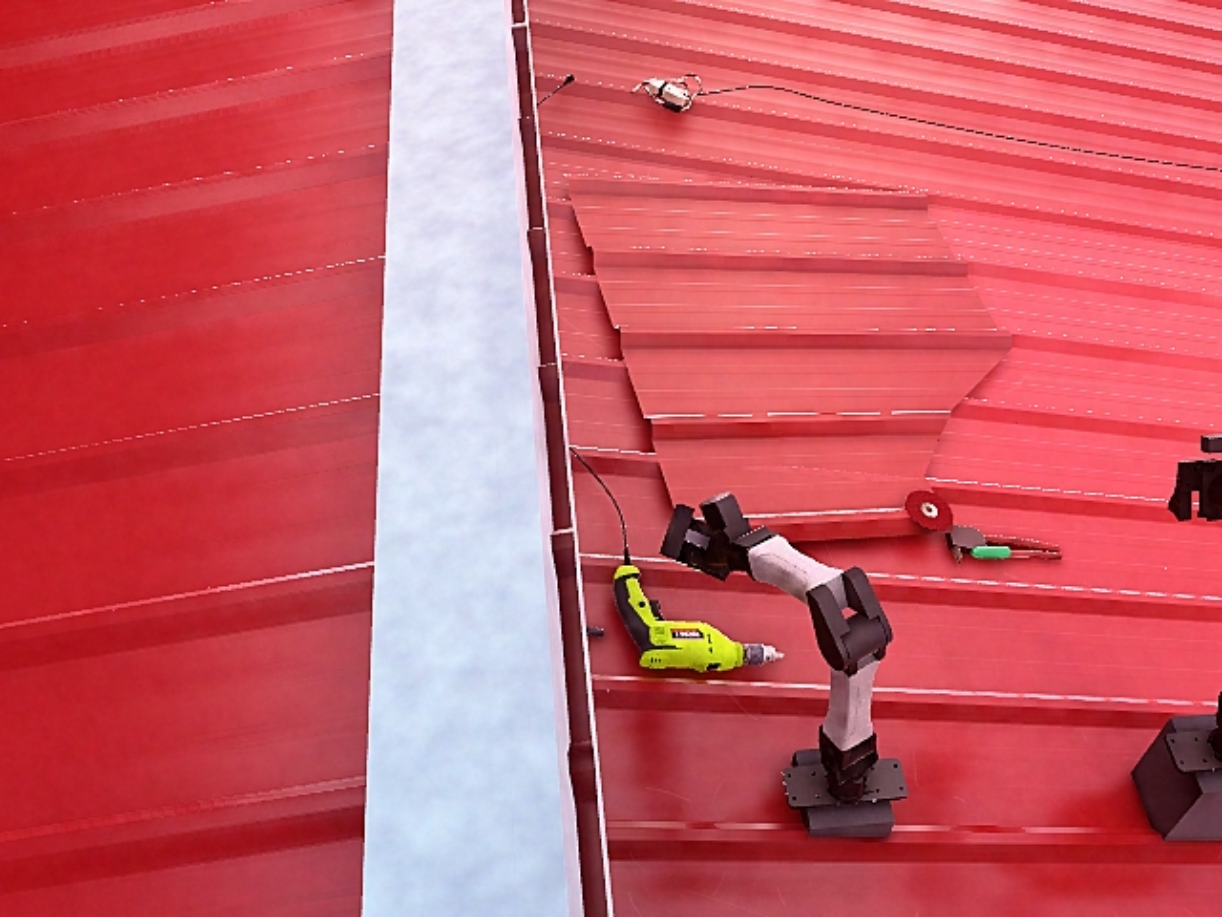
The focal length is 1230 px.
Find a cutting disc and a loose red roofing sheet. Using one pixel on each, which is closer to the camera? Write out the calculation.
Cutting disc: pixel (919, 507), depth ~ 254.0 cm
Loose red roofing sheet: pixel (869, 283), depth ~ 305.2 cm
Depths: 254.0 < 305.2
Closer: cutting disc
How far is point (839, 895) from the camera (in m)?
1.994
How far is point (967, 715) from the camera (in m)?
2.274
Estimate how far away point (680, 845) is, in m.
1.962
